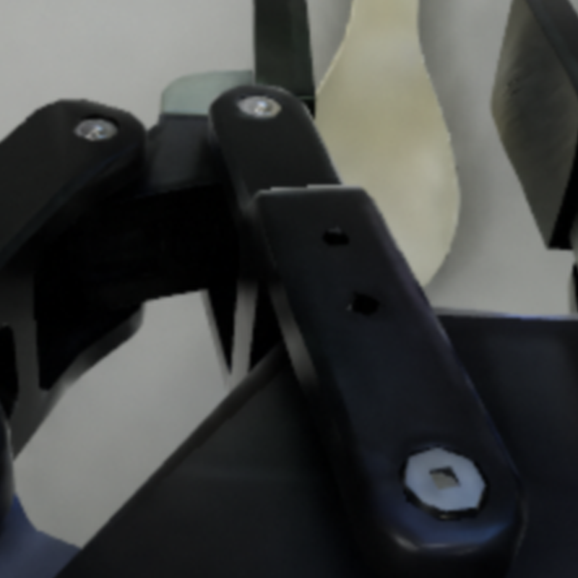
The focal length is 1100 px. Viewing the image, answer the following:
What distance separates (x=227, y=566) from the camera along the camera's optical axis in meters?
0.079

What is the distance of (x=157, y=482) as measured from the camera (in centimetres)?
8.4

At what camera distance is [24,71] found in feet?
0.698

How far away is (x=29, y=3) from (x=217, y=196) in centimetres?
10.8

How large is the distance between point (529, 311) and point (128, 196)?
13.7cm

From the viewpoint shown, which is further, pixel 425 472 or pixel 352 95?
pixel 352 95

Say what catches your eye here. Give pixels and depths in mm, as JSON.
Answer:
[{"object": "spoon", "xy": [389, 118], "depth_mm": 218}]

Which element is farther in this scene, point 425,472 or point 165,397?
point 165,397

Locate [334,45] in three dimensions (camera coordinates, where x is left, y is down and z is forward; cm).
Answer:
(-0.9, -4.8, 21.6)

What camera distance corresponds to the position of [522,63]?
6.12 inches

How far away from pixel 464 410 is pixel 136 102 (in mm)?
147

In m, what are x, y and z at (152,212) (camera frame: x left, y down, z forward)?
(0.015, -0.008, 0.119)

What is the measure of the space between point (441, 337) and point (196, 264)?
4.4cm

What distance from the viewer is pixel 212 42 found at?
214 mm

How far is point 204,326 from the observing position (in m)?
0.231

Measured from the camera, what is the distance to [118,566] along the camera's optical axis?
78 millimetres

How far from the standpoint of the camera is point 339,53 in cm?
20.8

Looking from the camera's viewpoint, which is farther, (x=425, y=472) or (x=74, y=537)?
(x=74, y=537)
